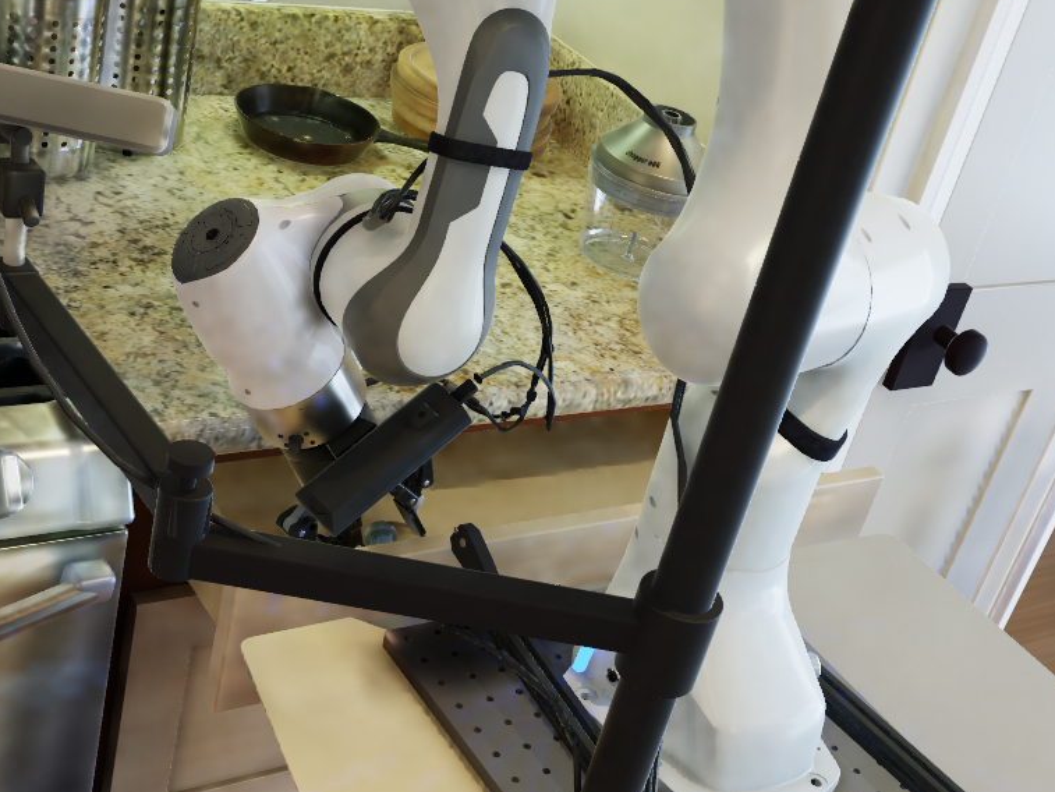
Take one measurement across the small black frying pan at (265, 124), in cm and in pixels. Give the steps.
Real size ~ 19.0 cm
Edge pixels: (238, 117), (413, 137)
Apparent size = sqrt((413 - 238)**2 + (137 - 117)**2) = 176 px
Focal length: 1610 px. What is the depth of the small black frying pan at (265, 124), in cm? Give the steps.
Depth = focal length * real size / apparent size = 1610 * 19.0 / 176 = 173.8 cm
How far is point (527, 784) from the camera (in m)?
1.078
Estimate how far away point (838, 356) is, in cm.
103.4
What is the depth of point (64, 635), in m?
1.222
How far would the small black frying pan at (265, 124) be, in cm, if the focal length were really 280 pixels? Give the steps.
Depth = focal length * real size / apparent size = 280 * 19.0 / 176 = 30.2 cm
